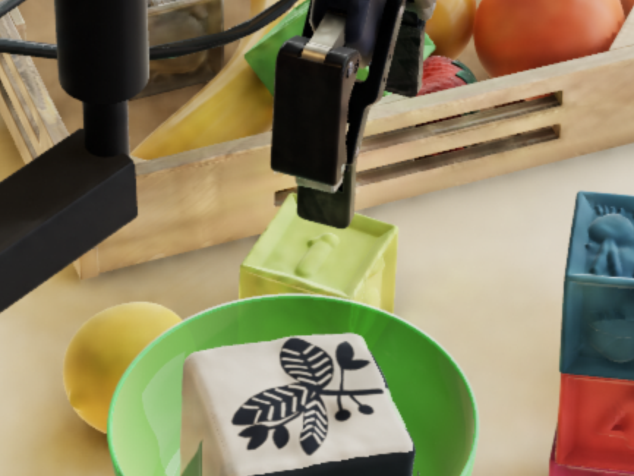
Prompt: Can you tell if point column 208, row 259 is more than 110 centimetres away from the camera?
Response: Yes

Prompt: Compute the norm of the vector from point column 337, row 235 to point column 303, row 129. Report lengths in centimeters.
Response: 24 centimetres

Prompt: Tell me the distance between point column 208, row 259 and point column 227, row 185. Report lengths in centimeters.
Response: 4 centimetres

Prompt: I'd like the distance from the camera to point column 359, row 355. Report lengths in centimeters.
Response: 156 centimetres

